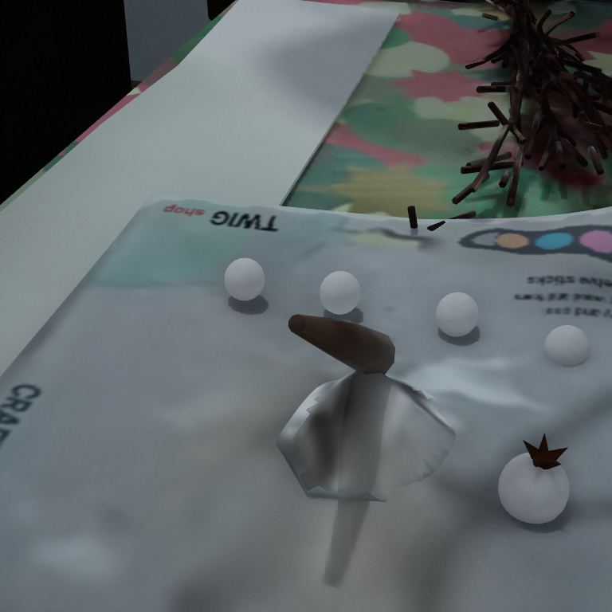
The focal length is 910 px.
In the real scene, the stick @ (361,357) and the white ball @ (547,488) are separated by 3.9 centimeters, point to point.
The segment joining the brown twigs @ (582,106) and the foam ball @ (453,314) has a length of 13.9 centimeters.
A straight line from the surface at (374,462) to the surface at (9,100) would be 55.8 centimeters long.
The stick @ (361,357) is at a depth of 16.5 centimeters.
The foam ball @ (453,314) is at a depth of 20.7 centimeters.
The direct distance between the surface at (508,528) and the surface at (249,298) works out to 8.7 centimeters.
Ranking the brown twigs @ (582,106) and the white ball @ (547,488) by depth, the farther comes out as the brown twigs.
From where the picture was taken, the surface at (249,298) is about 21.9 centimeters away.
